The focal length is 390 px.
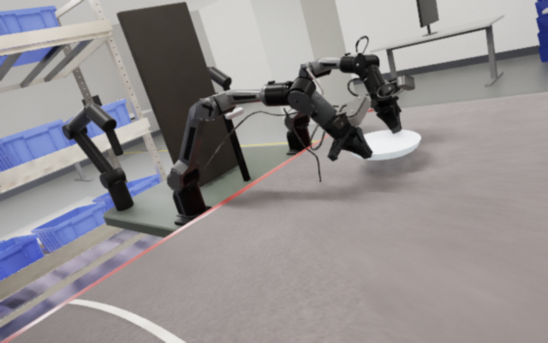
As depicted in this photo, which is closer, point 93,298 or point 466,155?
point 93,298

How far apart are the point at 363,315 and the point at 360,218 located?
29.8 cm

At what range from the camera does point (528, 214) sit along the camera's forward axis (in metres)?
0.671

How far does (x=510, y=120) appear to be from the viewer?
1124mm

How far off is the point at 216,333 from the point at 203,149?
3.387ft

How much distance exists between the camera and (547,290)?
50.5 cm

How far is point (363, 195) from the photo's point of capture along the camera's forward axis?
927mm

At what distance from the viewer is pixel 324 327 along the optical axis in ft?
1.823

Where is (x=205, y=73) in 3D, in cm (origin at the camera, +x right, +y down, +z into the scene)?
(-27.5, -39.1, 156.8)

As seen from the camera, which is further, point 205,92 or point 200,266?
point 205,92

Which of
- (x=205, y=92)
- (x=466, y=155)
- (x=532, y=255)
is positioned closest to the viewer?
(x=532, y=255)

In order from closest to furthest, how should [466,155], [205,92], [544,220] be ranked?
[544,220] < [466,155] < [205,92]

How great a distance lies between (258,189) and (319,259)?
481 millimetres

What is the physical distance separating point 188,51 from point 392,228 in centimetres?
109.8

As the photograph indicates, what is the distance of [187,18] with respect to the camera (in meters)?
1.508

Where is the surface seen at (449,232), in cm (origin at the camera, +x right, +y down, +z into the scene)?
(30.6, 10.7, 68.7)

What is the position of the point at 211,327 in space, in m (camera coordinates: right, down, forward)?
(-0.100, 0.248, 0.625)

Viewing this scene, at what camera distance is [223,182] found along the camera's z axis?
5.137 feet

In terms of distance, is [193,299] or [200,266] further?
[200,266]

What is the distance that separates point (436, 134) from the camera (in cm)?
119.3

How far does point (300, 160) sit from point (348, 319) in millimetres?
810

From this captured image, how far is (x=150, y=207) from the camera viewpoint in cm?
153.1
